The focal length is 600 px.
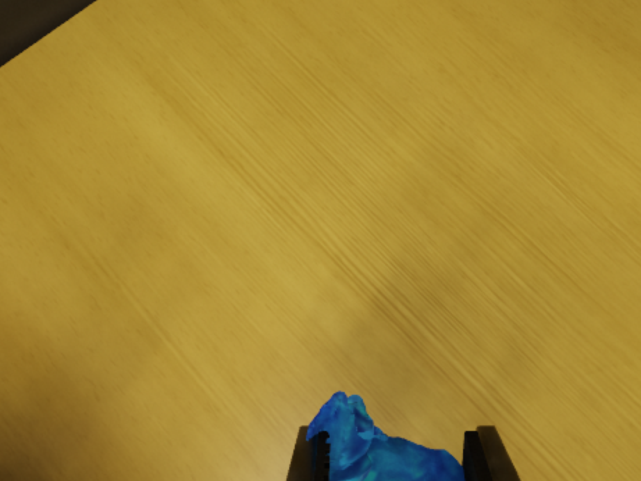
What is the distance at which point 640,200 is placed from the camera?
0.49 m

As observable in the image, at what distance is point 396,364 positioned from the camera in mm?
456

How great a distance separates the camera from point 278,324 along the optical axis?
18.35 inches

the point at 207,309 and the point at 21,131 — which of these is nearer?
the point at 207,309

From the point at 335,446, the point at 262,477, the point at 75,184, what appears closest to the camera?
the point at 335,446

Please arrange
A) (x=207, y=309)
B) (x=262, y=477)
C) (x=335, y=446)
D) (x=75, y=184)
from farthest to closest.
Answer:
(x=75, y=184) → (x=207, y=309) → (x=262, y=477) → (x=335, y=446)

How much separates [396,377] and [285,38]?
30.9 cm

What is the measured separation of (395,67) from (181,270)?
25.3 centimetres

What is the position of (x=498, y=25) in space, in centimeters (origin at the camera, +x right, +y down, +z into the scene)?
(16.2, -19.5, 53.8)

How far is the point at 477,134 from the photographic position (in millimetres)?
508

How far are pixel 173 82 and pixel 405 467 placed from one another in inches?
17.97

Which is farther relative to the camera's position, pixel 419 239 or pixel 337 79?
pixel 337 79

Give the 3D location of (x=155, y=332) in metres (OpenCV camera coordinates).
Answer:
(-0.126, 0.071, 0.466)

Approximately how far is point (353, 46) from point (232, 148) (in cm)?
14.2

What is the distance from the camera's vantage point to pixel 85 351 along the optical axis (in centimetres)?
46.4

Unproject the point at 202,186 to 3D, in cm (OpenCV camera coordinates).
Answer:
(-9.7, -4.4, 49.9)

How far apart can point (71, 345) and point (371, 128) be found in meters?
0.29

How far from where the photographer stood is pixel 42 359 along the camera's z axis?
0.46 m

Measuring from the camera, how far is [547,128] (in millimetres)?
509

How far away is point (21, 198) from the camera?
1.636ft

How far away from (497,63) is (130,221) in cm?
34.3

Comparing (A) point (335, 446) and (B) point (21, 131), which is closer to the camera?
(A) point (335, 446)

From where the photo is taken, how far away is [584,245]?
0.48m
